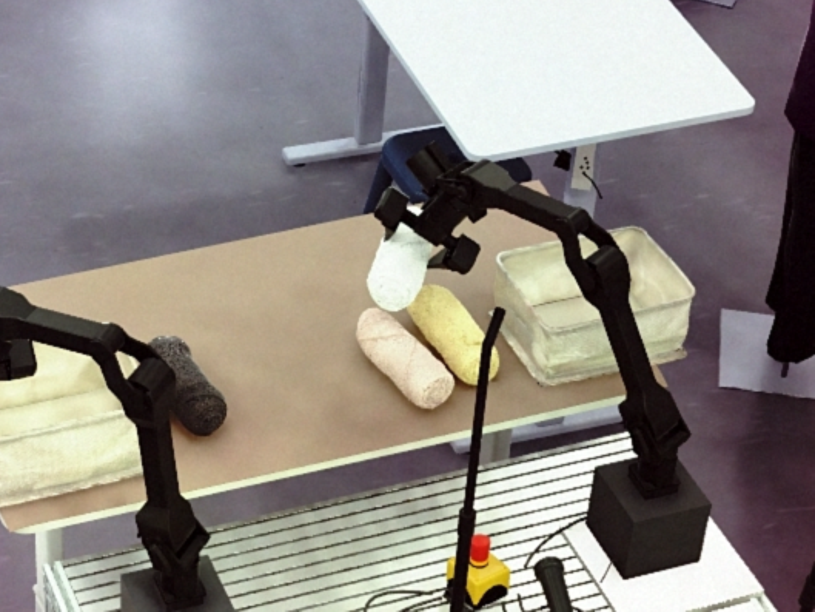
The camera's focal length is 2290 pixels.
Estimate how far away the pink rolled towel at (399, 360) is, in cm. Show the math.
Real size ≈ 7.8 cm
Endpoints: (386, 374), (418, 341)
Apparent size = sqrt((418 - 386)^2 + (374 - 341)^2) = 46 px
Depth = focal length * real size / apparent size = 2290 * 7.8 / 46 = 388.3 cm
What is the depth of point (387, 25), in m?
4.80
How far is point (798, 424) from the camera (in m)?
5.24
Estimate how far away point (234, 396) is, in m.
3.81
